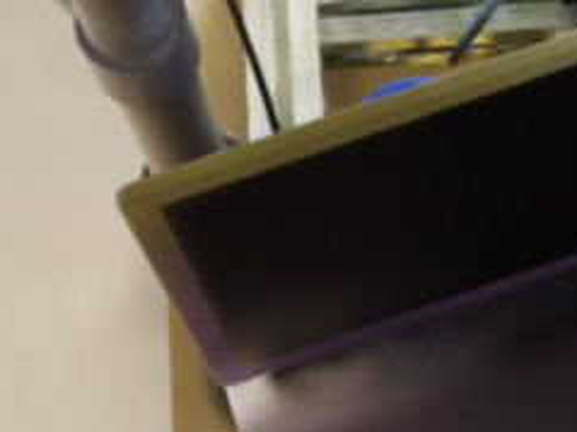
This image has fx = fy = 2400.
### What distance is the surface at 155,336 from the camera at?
2.04 metres

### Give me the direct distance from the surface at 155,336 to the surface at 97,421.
0.08 metres

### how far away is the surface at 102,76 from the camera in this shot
1.01 metres

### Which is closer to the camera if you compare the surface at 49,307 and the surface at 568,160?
the surface at 568,160

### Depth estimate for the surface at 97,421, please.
2.02 metres

